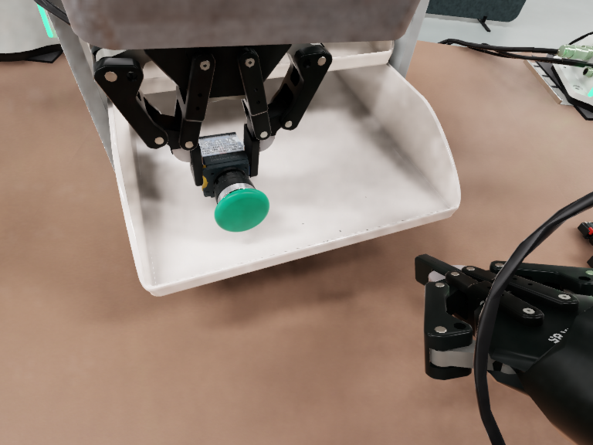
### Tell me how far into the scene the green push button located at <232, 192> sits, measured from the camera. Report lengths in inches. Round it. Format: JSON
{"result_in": 9}

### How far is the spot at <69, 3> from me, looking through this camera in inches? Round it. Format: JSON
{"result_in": 4}

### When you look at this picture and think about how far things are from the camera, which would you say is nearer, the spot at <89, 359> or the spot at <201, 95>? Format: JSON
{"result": "spot at <201, 95>"}

